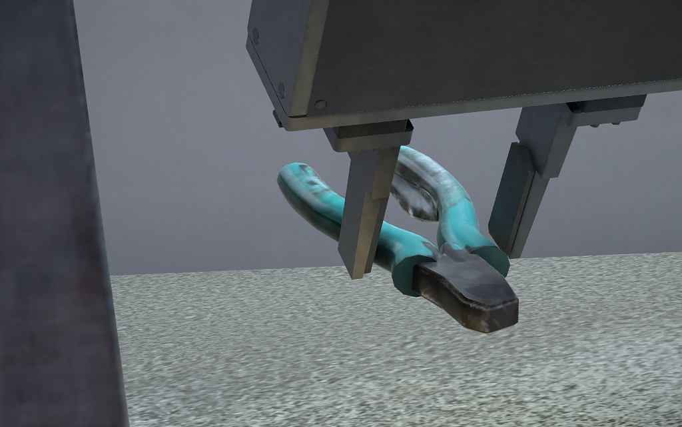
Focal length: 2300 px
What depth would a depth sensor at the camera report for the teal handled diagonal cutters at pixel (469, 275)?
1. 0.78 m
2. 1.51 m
1
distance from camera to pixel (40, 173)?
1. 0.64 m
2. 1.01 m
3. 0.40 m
3
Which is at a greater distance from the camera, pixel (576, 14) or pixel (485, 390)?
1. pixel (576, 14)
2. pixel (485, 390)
2
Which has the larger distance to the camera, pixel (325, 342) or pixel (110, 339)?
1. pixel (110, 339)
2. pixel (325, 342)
2
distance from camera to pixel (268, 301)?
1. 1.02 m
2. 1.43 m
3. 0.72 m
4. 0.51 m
2
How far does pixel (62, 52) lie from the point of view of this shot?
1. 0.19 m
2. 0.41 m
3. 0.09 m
2
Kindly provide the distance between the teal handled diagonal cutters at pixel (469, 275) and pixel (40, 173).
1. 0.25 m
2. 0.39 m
2
